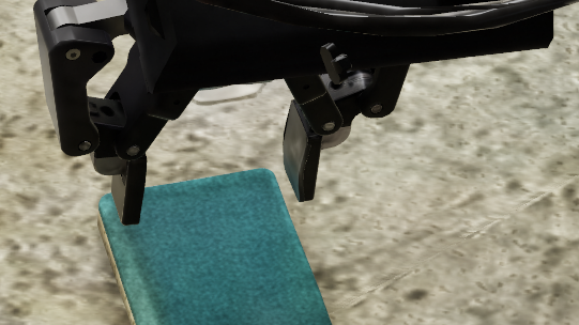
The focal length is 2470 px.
(1) Is the distance from the camera to pixel (369, 26) greater than the distance to pixel (295, 214)?
Solution: No
(2) Estimate the depth separation of pixel (293, 243) relative to pixel (219, 41). Tell me briefly.
Solution: About 25.0 cm further away.
(3) I'm checking: pixel (465, 149) further than 140 cm from the camera?
Solution: No
(4) the depth at pixel (410, 111)? Tell me briefly.
Solution: 109.4 cm.
